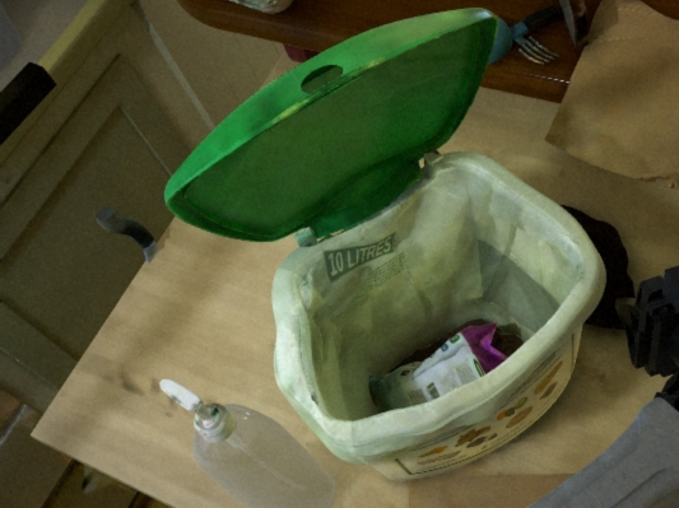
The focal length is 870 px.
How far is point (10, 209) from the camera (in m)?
1.385
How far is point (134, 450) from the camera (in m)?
0.958
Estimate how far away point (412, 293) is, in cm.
84.3
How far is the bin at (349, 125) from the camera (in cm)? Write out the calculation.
Real size ≈ 27.5 cm
Opposite edges: (193, 225), (492, 50)
Size in pixels = √((492 - 193)² + (225 - 50)²) = 346 px
Depth = focal length × real size / size in pixels = 870 × 27.5 / 346 = 69.1 cm
